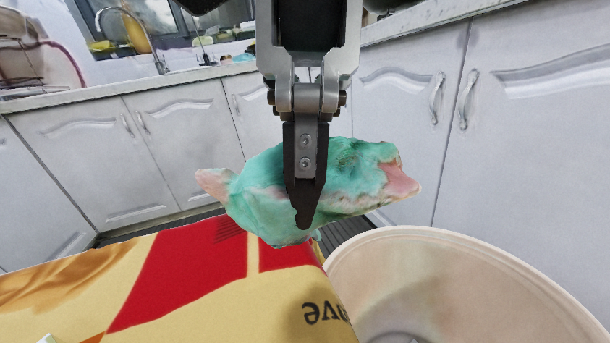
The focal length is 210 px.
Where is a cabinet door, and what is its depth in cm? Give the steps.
Location: (111, 142)
Edges: (58, 180), (142, 136)
Size in pixels = √((142 - 58)² + (180 - 136)²) = 95 px
Physical size ≈ 48.1 cm
Depth = focal length · physical size / size in pixels = 210 · 48.1 / 95 = 106.3 cm
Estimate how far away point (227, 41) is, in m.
1.514
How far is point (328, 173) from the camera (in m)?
0.125
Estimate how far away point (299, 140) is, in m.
0.093
